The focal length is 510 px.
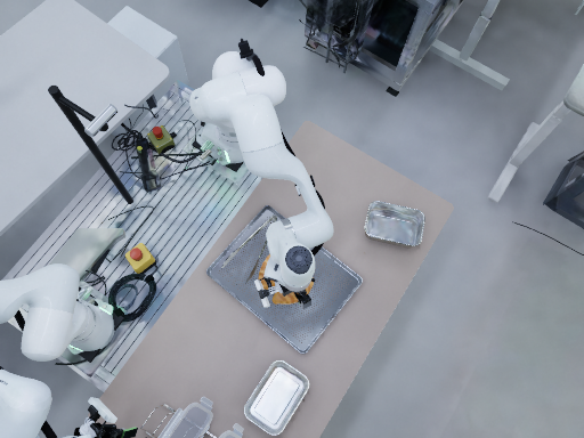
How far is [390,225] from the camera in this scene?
172.7 cm

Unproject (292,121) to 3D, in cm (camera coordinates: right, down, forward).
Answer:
(0.3, -53.7, 283.3)

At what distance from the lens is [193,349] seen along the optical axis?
61.69 inches

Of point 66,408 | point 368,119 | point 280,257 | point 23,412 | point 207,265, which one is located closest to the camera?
point 23,412

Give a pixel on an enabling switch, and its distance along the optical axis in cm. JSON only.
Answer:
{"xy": [147, 157], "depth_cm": 190.5}

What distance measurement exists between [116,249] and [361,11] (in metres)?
1.565

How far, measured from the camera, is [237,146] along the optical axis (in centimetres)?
183.0

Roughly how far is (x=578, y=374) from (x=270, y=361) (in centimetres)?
166.7

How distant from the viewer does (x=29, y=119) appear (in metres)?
1.807

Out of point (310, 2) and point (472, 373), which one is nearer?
point (472, 373)

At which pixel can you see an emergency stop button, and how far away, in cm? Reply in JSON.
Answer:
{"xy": [161, 135], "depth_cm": 188.6}

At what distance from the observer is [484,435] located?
2.296 meters

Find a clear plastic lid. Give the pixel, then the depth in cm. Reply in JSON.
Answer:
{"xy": [199, 421], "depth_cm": 142.2}

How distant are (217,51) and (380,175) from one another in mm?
1619

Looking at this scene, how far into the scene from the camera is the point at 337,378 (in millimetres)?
1550

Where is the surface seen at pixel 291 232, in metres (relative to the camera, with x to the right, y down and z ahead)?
(-0.001, 0.034, 1.331)

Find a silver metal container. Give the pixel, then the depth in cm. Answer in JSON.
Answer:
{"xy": [285, 394], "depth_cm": 152.8}

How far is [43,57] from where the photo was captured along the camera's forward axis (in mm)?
1901

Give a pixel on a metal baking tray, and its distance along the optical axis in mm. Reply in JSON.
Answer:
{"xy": [221, 259], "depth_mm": 1667}

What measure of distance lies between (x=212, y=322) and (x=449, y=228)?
1.512 meters

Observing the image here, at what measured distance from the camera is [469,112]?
2900 millimetres

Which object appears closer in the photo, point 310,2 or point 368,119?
point 310,2
